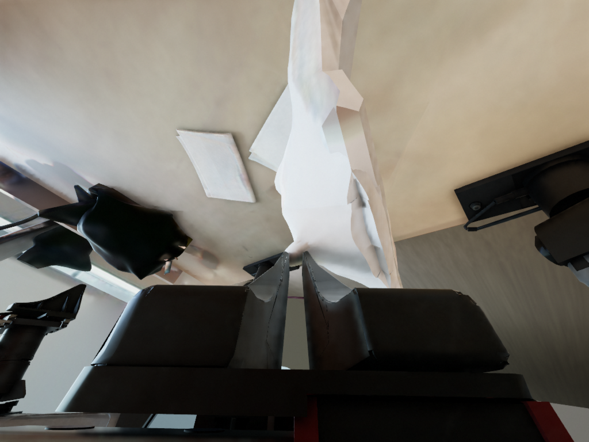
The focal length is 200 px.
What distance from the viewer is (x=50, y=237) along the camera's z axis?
85.9 cm

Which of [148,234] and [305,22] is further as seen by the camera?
[148,234]

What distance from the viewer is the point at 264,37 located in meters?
0.258

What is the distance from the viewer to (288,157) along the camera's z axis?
14.4cm

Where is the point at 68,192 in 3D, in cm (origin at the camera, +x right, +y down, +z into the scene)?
(-76.5, -9.6, 67.9)

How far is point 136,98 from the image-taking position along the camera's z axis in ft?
1.201

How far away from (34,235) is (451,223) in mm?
1474

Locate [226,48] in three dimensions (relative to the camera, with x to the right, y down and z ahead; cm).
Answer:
(-9.4, -23.8, 27.7)

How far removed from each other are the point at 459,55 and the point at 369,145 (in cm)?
23.9

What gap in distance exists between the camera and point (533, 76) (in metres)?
0.221

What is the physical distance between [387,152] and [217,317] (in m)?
0.351

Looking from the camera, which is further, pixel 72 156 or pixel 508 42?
pixel 72 156

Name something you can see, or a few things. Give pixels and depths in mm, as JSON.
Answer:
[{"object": "folded towel", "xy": [209, 159], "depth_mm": 403}, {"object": "crumpled white towel", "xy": [325, 128], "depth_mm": 101}]

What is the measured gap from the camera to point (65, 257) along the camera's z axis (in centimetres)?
87.7

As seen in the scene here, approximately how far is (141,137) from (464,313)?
22.18 inches

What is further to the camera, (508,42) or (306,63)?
(508,42)

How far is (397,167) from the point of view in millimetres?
330

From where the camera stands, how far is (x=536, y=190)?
0.866 feet
